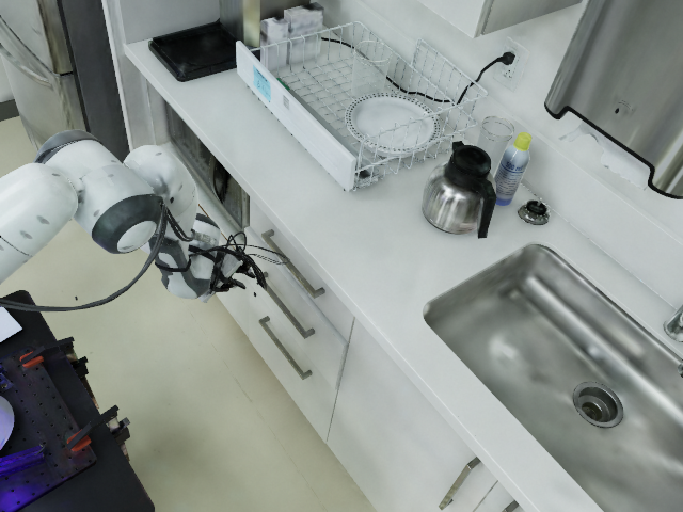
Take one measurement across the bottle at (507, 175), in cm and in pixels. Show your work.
Physical size ≈ 6.3 cm
Edges: (496, 171), (520, 180)
Apparent size = √((520 - 496)² + (180 - 171)²) = 26 px
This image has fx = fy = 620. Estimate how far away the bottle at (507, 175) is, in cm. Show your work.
Depth = focal length · physical size / apparent size = 620 · 6.3 / 26 = 150.2 cm
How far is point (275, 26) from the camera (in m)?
1.763
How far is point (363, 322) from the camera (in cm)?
132.5
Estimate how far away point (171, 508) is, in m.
1.810
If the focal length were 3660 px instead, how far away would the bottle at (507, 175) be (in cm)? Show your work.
Depth = focal length · physical size / apparent size = 3660 · 6.3 / 26 = 886.8 cm
